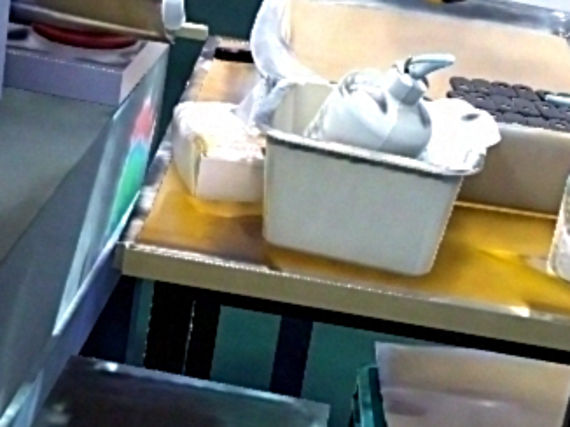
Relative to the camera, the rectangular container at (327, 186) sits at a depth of 107.4 centimeters.
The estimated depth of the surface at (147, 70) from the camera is 119.7 centimeters.
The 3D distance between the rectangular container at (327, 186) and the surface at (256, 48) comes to 29.9 centimeters.
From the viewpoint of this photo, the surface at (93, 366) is 104.0 centimeters away.
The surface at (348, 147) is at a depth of 105.1 centimeters.
